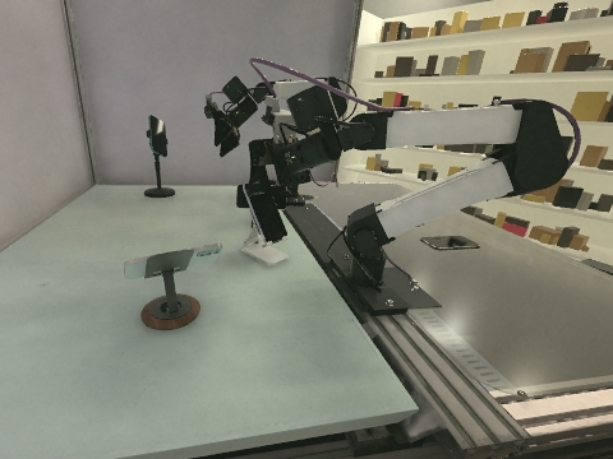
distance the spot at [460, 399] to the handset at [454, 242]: 546 millimetres.
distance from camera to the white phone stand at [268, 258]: 685 millimetres.
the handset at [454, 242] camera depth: 882 millimetres.
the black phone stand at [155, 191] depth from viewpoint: 1063 millimetres.
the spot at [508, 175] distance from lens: 500 millimetres.
